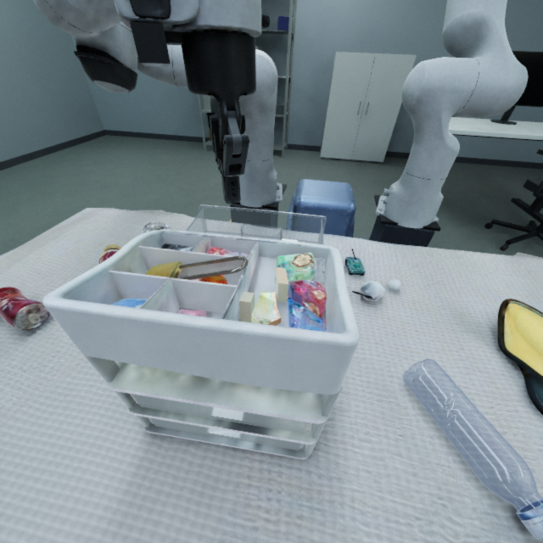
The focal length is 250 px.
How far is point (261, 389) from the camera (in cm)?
23.9
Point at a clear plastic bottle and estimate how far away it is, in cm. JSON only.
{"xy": [502, 457], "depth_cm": 26.8}
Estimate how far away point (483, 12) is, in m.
0.511
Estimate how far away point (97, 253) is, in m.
0.603
